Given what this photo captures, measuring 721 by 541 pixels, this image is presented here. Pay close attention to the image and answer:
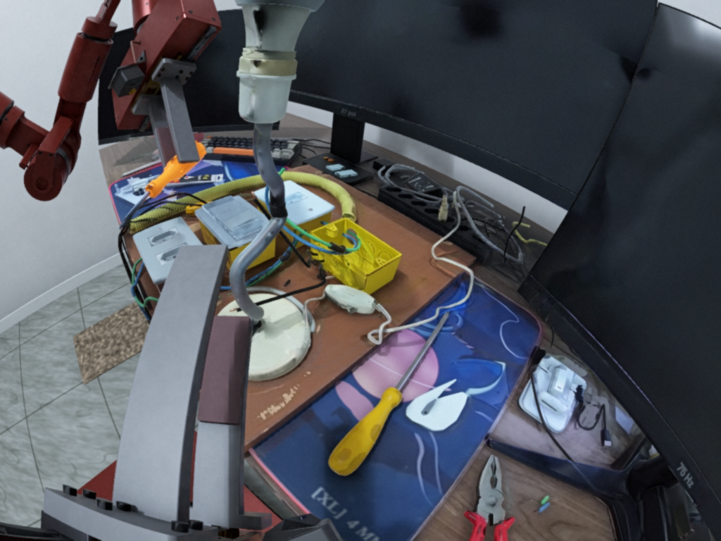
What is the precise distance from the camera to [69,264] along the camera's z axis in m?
1.145

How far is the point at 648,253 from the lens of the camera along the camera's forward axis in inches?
7.44

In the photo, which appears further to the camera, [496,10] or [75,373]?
[75,373]

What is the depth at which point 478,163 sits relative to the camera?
322 mm

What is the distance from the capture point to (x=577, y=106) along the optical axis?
9.03 inches

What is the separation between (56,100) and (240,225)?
1.375 m

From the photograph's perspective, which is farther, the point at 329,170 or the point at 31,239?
the point at 31,239

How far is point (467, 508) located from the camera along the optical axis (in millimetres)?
224

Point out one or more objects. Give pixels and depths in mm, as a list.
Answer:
- desk lamp (265, 29): 141 mm
- yellow conduit (324, 182): 590 mm
- pliers (481, 508): 215 mm
- orange screwdriver (172, 167): 219 mm
- long yellow screwdriver (343, 461): 234 mm

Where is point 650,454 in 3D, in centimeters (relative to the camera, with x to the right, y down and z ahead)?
(37.4, 23.6, 22.6)

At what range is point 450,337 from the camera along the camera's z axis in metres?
0.379

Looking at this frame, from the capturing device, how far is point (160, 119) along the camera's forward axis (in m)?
0.234

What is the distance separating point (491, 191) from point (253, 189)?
23.23 inches

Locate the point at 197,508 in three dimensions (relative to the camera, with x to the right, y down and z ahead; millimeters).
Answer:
(-65, 95, 87)

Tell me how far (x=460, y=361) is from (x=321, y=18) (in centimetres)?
53.1

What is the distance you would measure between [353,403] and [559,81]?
39.4cm

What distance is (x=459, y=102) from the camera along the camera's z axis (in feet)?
1.014

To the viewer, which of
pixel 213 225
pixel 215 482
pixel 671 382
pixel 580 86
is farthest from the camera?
pixel 213 225
